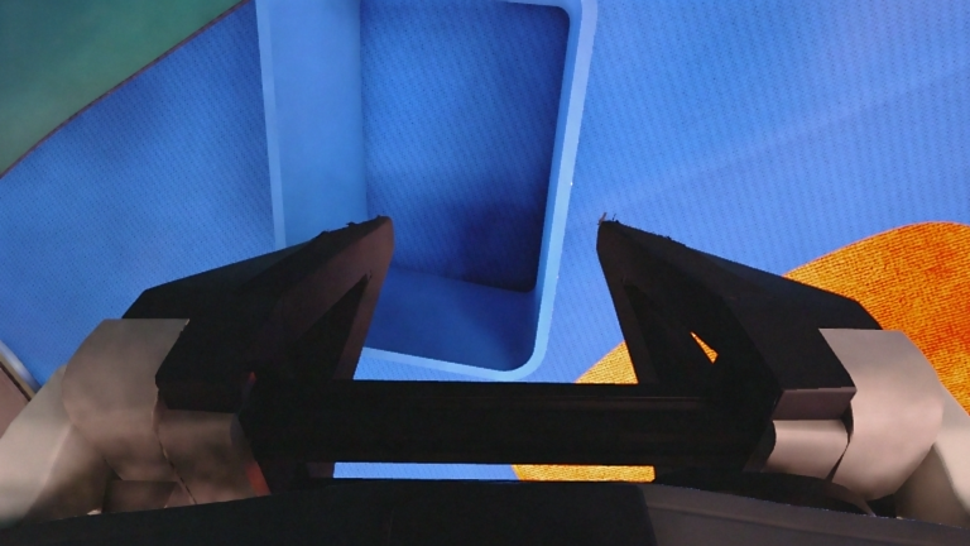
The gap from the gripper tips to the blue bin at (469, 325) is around 119 millimeters.
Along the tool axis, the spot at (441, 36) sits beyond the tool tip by 140 millimeters.
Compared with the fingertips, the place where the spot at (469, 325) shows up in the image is lower.
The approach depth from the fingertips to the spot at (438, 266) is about 113 millimeters.
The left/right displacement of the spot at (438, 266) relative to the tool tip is 31 millimeters left.
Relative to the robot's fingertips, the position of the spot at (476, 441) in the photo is lower.
